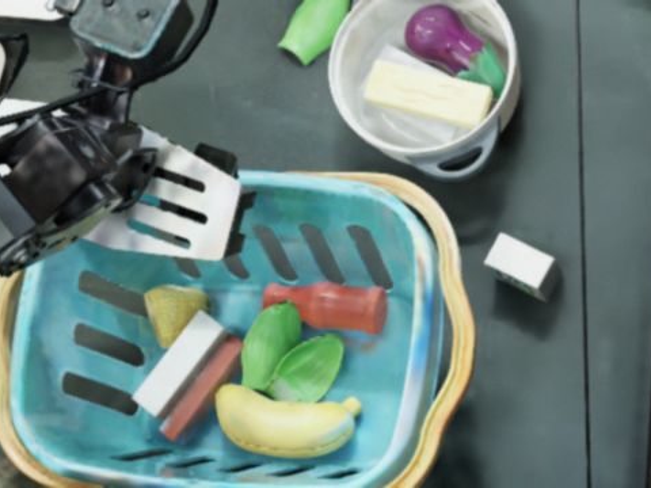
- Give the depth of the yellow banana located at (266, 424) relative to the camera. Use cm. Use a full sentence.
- The photo places the yellow banana located at (266, 424) at a depth of 115.7 cm.
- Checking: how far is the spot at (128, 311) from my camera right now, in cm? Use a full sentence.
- Relative to the camera, the spot at (128, 311) sits at a depth of 124.0 cm.
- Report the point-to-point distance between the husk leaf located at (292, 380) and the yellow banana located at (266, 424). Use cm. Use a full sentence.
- Measured point to point, the husk leaf located at (292, 380) and the yellow banana located at (266, 424) are 4.3 cm apart.
